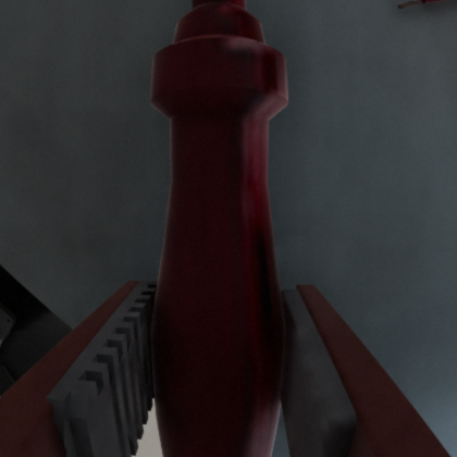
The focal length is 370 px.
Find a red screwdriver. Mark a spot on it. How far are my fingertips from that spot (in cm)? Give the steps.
Where the fingertips would meet: at (219, 329), depth ≈ 7.4 cm
Red screwdriver: at (207, 88), depth ≈ 4.7 cm
Forward = object depth − fingertip depth = 4.7 − 7.4 = -2.7 cm
Right of the fingertips ≈ -0.2 cm
Down from the fingertips ≈ -3.6 cm
Distance = √(forward² + right² + down²) = √((-2.7)² + (-0.2)² + (-3.6)²) = 4.5 cm
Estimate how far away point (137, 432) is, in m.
0.055
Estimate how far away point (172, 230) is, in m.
0.057
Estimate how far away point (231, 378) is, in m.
0.056
